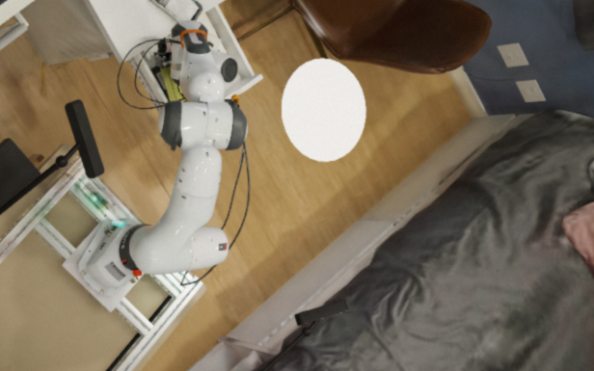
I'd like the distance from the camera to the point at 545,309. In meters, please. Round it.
Estimated at 3.8 meters.
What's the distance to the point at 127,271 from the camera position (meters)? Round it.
It's about 2.8 meters away.
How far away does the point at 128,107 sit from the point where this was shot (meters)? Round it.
About 3.8 meters from the camera.
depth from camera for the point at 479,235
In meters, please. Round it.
3.7 meters.
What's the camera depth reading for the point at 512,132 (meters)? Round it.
Approximately 4.2 meters.
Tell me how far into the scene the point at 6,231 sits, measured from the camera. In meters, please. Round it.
Maybe 2.8 meters.
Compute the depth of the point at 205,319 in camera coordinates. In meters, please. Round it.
Close to 4.0 meters.
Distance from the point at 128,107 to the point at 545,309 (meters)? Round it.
Around 1.7 meters.
